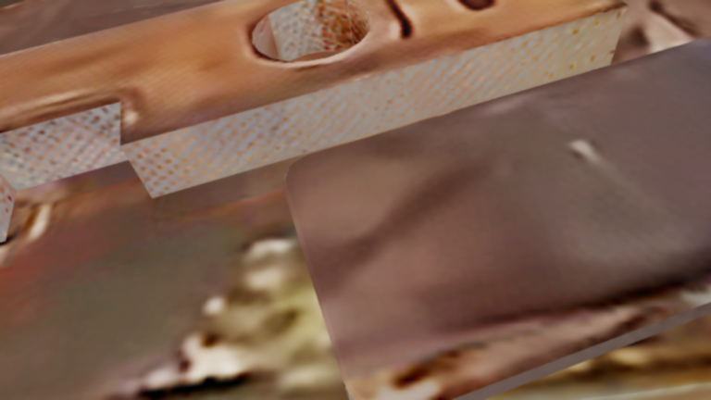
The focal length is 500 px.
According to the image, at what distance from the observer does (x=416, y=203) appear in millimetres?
107

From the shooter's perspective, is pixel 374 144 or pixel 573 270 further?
pixel 374 144

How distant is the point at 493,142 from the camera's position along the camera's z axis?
0.12m

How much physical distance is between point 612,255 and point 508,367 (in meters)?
0.03

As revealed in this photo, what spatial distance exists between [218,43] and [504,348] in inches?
4.28

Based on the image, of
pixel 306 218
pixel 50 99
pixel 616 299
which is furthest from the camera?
pixel 50 99

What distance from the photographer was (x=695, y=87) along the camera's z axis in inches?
4.82

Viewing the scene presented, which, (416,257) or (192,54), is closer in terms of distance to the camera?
(416,257)

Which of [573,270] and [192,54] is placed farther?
[192,54]

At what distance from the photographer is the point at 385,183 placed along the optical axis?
0.11 metres

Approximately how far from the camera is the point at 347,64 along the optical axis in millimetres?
125

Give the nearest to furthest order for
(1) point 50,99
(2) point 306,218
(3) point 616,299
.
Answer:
(3) point 616,299
(2) point 306,218
(1) point 50,99

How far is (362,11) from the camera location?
0.14 m

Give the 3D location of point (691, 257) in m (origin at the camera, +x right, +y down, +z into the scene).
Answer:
(0.062, 0.011, 0.091)

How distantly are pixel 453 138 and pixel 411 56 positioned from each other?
0.02m

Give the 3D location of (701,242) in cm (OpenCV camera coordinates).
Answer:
(6.5, 0.8, 9.3)

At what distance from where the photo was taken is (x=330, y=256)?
0.10 meters

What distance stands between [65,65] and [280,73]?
6.5cm

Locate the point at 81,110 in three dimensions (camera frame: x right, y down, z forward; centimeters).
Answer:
(-6.8, -2.2, 12.4)

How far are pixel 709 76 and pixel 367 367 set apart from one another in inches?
4.44

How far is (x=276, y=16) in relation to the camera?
150 mm

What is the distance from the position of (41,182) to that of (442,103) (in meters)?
0.11

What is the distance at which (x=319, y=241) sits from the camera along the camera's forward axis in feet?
0.34
